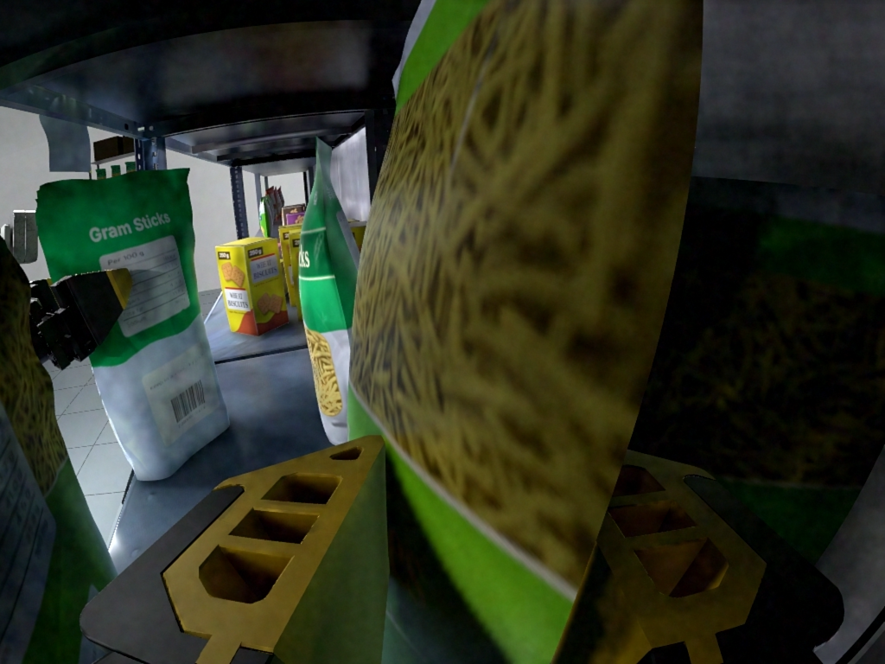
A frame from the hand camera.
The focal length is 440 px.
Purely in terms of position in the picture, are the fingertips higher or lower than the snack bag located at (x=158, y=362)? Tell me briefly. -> The fingertips are lower in the picture.
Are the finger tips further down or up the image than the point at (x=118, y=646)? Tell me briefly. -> The finger tips are further up in the image.
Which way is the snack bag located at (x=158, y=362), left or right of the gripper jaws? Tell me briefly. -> Left, as far as I can tell.
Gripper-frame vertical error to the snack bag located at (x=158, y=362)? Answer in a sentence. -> It's 13.2 cm down in the gripper's frame.
